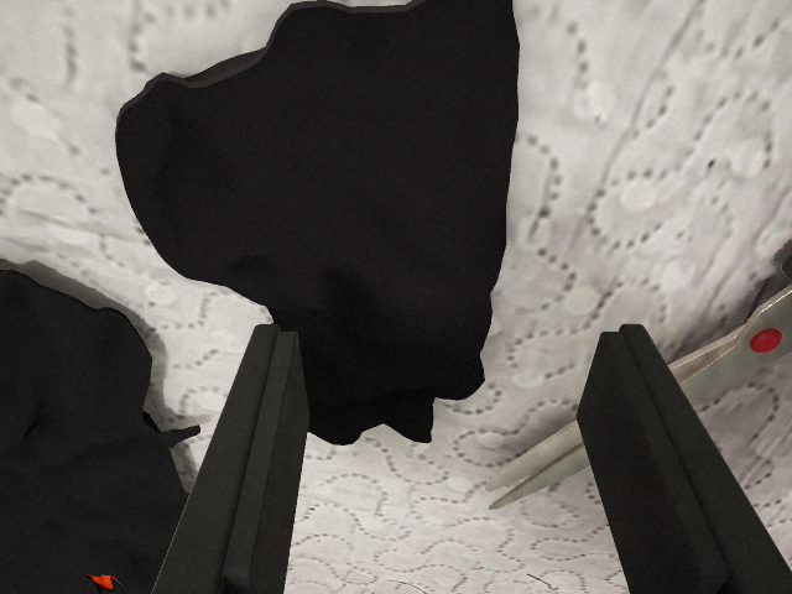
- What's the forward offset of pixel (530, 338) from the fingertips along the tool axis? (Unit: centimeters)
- It's 4.4 cm.
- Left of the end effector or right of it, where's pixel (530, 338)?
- Right!
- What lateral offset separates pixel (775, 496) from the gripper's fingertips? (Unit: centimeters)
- Around 12.3 cm right.
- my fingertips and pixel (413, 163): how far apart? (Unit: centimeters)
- 4.1 cm in a straight line.
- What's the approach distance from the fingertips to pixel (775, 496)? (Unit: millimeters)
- 42 mm or so.
